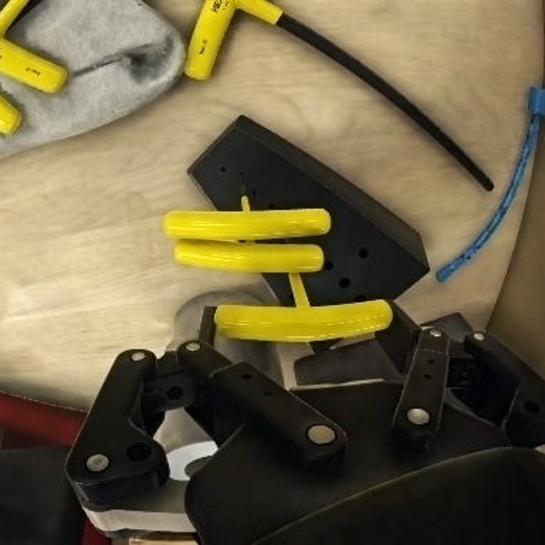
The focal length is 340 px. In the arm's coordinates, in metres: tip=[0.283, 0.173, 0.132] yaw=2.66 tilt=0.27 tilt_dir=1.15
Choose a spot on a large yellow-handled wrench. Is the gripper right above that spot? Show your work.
Large yellow-handled wrench: pixel (213, 19)
Going straight down, the gripper lands at: (270, 225)
Offset right in the image ≈ -0.038 m
Offset up in the image ≈ 0.148 m
Image right, in the arm's axes = (cos(yaw), sin(yaw)) = (cos(2.66), sin(2.66)) = (-0.886, 0.463)
Image up, in the arm's axes = (-sin(yaw), cos(yaw)) = (-0.463, -0.886)
Move = offset right × image right + offset up × image up = -0.038 × (-0.886, 0.463) + 0.148 × (-0.463, -0.886) = (-0.035, -0.149) m
New position = tip + move = (0.283, 0.173) + (-0.035, -0.149) = (0.248, 0.024) m
Distance to move = √((-0.035)² + (-0.149)²) = 0.153 m
Lined up (within 0.02 m)? 0.153 ≥ 0.02, so no
